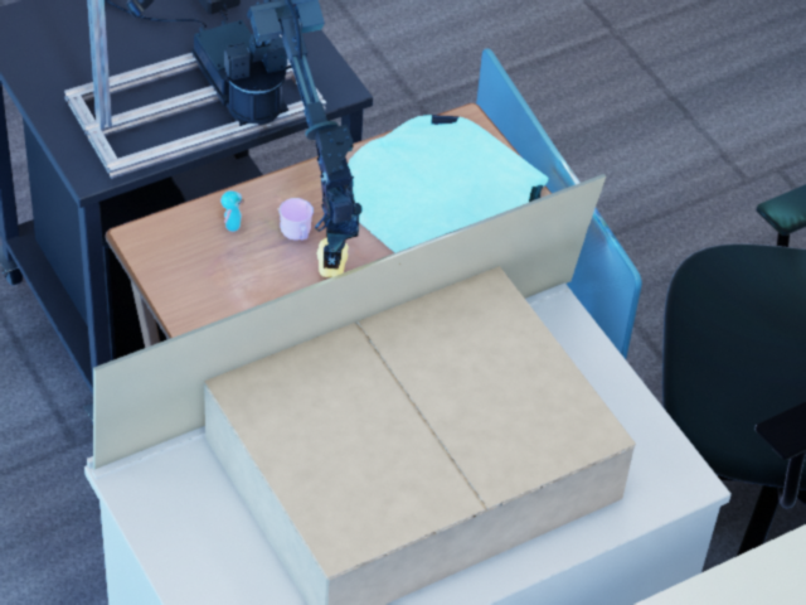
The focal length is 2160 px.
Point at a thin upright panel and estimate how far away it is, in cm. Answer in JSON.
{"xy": [160, 377], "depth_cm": 304.8}
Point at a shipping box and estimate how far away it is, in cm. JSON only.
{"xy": [461, 409], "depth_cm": 311.1}
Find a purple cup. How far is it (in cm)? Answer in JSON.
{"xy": [291, 213], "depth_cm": 335.3}
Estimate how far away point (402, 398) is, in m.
3.117
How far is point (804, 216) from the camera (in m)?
3.544
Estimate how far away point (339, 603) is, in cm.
297.4
